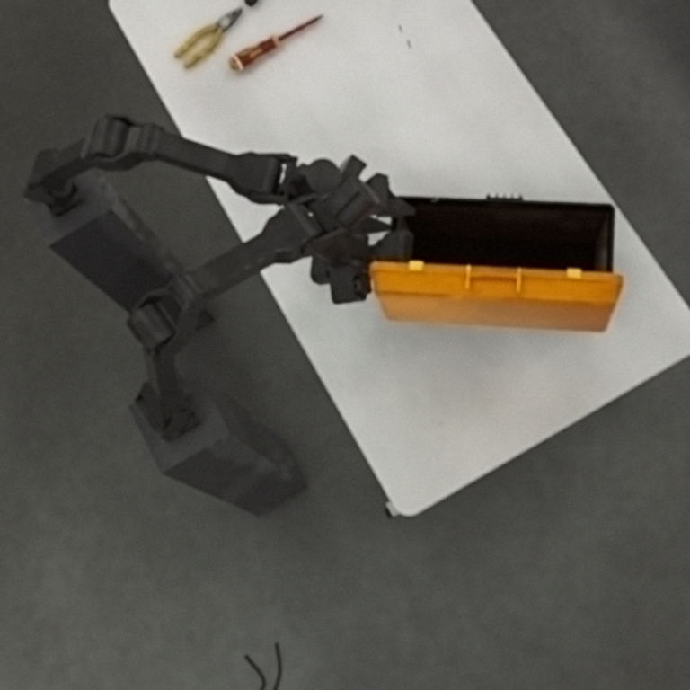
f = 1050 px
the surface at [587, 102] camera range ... 270 cm
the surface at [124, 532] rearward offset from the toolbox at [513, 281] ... 110 cm
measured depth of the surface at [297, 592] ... 249 cm
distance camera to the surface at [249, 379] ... 265 cm
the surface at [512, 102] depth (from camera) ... 192 cm
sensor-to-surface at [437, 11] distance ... 199 cm
